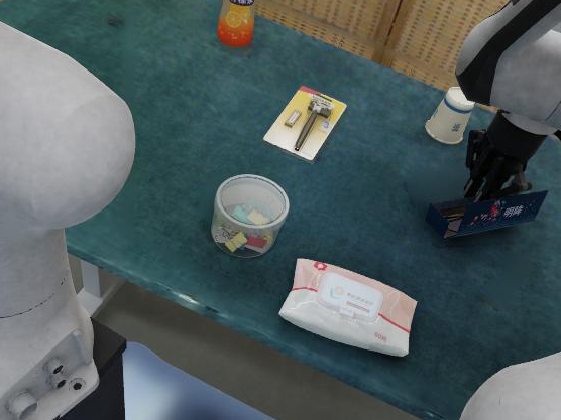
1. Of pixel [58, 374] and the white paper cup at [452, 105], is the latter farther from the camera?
Yes
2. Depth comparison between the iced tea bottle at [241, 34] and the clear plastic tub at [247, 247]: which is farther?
The iced tea bottle
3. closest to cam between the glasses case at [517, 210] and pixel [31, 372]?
Pixel [31, 372]
